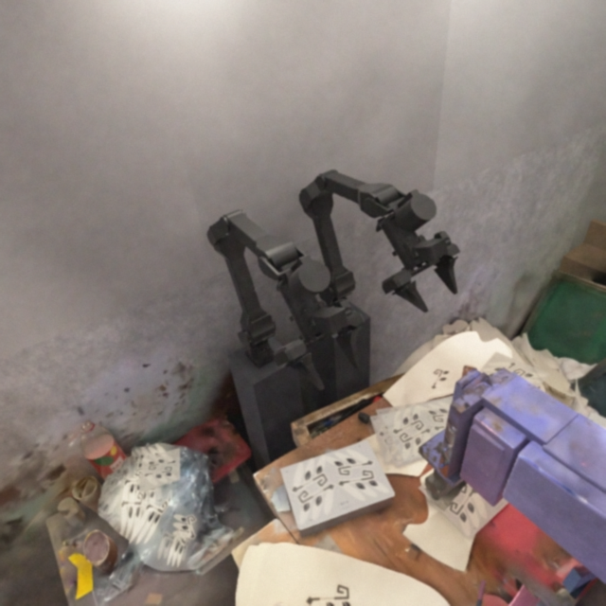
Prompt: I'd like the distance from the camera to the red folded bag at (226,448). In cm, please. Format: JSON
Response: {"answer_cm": 145.9}

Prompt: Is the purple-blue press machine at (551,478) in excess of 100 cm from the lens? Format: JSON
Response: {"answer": false}

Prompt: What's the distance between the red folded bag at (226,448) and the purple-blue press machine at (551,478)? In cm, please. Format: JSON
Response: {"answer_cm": 103.5}

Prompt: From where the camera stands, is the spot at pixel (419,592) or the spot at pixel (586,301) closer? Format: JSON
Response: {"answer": "spot at pixel (419,592)"}

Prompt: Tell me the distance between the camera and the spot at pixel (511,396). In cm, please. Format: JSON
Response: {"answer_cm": 73.2}

